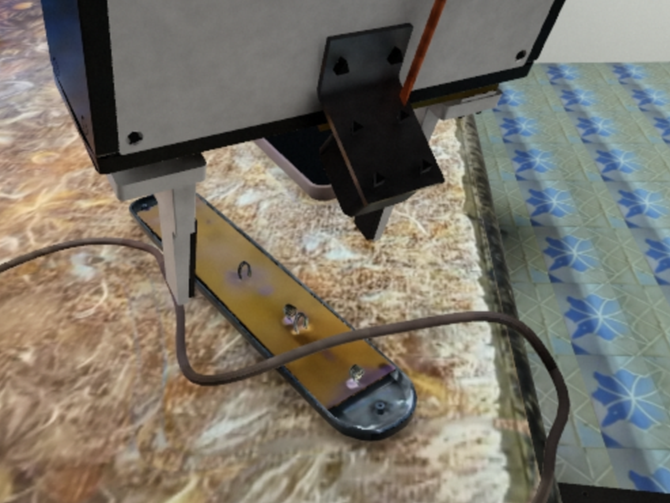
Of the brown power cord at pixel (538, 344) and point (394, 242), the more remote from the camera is point (394, 242).
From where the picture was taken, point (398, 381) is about 30.1 centimetres away.
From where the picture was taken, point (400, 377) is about 30.1 centimetres away.
